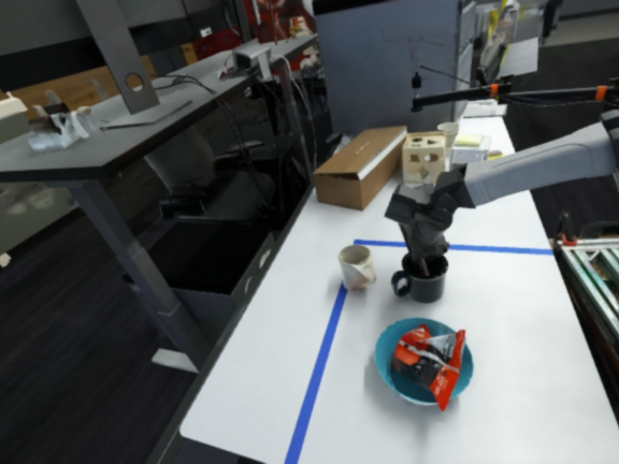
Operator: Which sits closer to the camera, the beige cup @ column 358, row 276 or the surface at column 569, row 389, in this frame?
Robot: surface at column 569, row 389
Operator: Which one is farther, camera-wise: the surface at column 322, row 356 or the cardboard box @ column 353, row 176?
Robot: cardboard box @ column 353, row 176
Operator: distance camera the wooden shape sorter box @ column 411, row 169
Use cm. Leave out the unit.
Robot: 118.9
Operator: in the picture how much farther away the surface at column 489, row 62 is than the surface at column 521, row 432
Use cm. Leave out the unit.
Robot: 143.9
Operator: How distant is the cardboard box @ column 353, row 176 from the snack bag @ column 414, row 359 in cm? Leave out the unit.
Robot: 89.4
